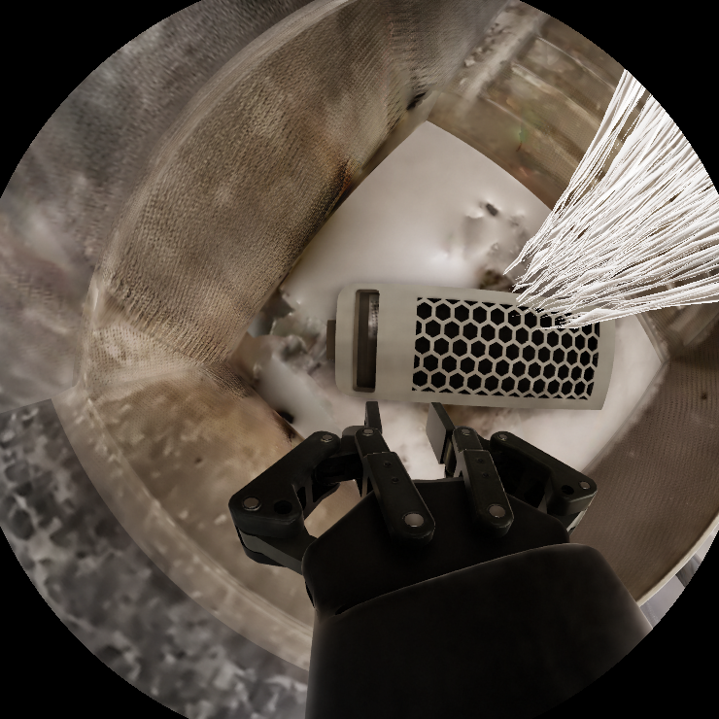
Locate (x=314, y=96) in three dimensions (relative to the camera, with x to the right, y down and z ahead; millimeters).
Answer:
(-28, -162, 111)

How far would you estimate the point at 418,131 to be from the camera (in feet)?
0.647

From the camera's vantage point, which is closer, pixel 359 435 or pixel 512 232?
pixel 359 435

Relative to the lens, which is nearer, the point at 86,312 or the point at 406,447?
the point at 86,312

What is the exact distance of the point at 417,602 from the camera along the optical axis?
29 mm

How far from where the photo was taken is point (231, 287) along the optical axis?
0.199 meters

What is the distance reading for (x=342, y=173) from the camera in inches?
7.50

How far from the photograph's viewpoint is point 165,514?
0.386 ft

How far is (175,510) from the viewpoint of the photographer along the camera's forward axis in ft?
0.407

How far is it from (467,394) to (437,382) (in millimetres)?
30

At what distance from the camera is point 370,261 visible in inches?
8.93

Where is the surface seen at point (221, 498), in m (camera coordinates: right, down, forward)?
(-0.096, 0.096, 0.154)

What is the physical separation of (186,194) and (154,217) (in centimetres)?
2.2

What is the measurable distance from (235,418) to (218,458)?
49 mm

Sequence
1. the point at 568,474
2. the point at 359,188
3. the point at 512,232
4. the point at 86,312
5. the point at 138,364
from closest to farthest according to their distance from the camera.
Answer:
the point at 568,474
the point at 86,312
the point at 138,364
the point at 512,232
the point at 359,188

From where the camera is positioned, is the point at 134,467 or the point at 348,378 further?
the point at 348,378

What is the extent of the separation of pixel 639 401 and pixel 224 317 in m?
0.432

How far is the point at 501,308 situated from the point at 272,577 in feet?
0.832

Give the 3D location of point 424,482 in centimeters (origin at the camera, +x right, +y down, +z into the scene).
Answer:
(2.3, 4.4, 8.9)

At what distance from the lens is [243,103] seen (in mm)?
88

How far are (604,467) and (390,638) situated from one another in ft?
0.985

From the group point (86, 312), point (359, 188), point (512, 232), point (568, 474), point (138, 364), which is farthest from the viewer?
point (359, 188)

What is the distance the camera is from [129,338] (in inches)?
5.59
